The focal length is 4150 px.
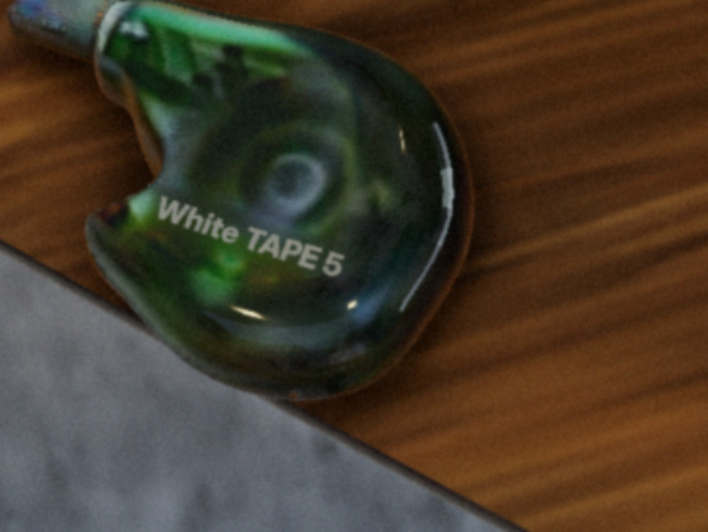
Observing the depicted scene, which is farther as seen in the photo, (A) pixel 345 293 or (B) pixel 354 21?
(B) pixel 354 21

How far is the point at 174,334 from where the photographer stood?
577 millimetres

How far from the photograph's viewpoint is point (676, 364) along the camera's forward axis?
590 mm

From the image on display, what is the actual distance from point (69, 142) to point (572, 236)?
7.5 centimetres

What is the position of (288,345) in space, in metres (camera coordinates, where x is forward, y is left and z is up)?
(0.571, 0.009, -0.011)

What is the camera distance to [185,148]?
0.581 m

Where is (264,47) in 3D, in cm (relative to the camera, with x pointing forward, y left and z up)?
(58.6, 1.3, 3.1)

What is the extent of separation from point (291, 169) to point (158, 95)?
0.073ft

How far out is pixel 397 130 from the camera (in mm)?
580

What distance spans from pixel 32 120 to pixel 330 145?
51 millimetres

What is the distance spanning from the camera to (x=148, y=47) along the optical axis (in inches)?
23.19

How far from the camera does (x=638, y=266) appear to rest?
0.596 meters

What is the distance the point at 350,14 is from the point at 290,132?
3.7 cm

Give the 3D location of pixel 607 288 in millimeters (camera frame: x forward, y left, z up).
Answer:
(595, -36, -3)

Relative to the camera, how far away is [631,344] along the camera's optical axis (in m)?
0.591

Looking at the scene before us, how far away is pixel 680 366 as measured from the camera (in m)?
0.590

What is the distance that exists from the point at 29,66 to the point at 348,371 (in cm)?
7.3

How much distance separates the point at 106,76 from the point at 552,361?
7.6 cm

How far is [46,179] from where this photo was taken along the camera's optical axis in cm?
60.2
